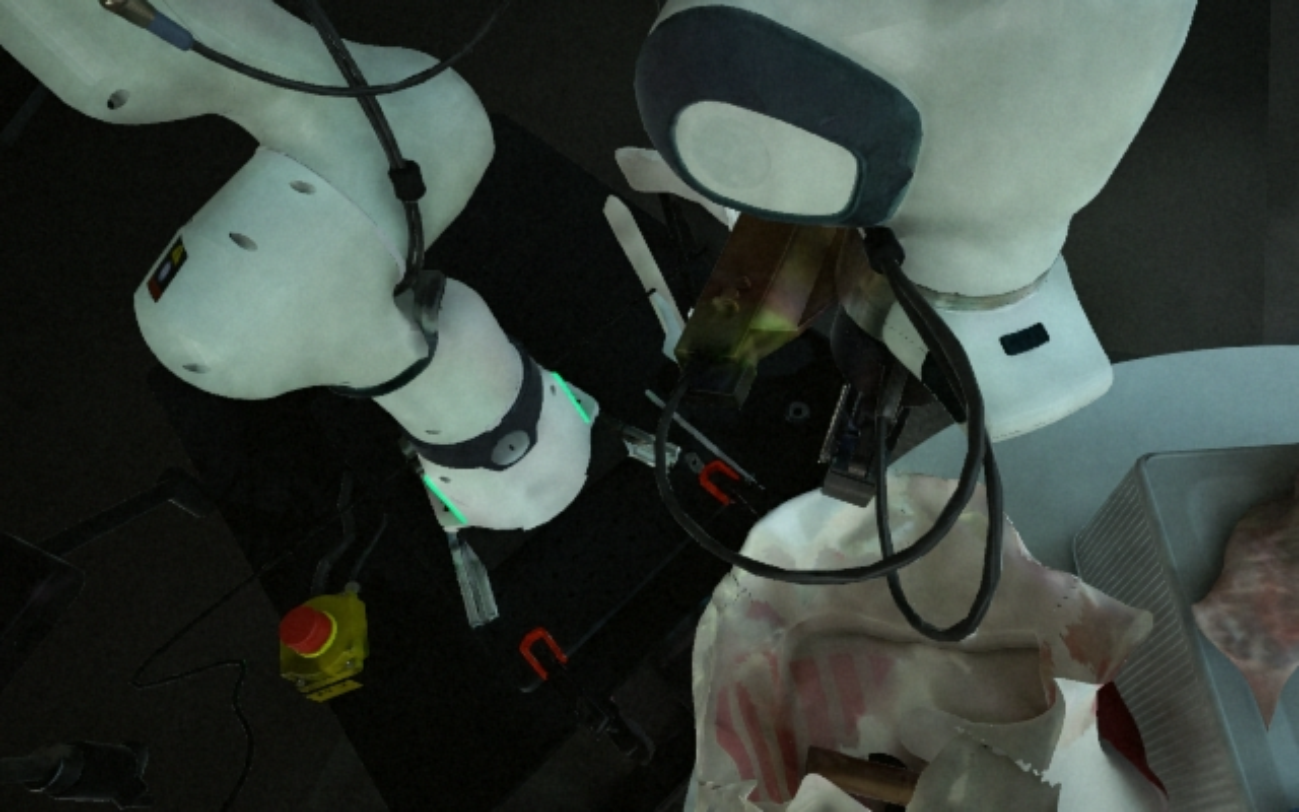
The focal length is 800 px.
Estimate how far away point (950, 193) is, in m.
0.279
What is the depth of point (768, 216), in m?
0.305
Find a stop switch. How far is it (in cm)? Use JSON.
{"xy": [344, 648], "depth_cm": 70.7}
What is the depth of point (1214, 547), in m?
0.499
